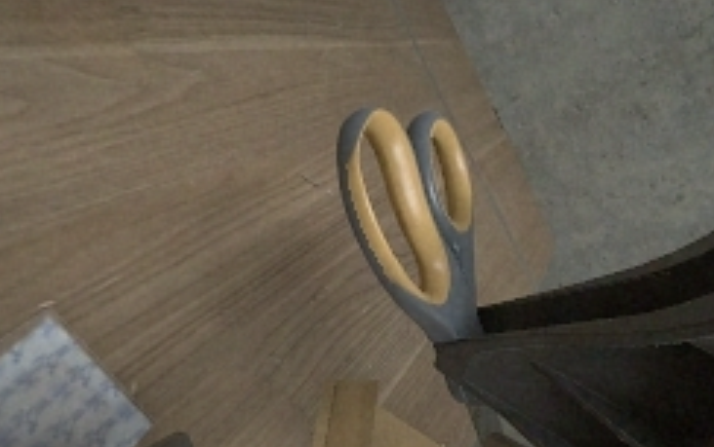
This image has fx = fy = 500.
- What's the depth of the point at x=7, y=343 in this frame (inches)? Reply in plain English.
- The distance from the camera to the point at x=7, y=343 is 7.4 in.
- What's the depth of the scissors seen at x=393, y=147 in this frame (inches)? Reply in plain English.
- The distance from the camera to the scissors seen at x=393, y=147 is 6.8 in.
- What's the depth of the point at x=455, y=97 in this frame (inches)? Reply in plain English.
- The distance from the camera to the point at x=455, y=97 is 30.2 in.
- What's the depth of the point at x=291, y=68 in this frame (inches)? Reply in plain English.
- The distance from the camera to the point at x=291, y=68 is 17.6 in.
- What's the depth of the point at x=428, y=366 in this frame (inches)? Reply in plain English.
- The distance from the camera to the point at x=428, y=366 is 16.8 in.
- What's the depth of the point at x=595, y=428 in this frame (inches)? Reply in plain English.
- The distance from the camera to the point at x=595, y=428 is 6.0 in.
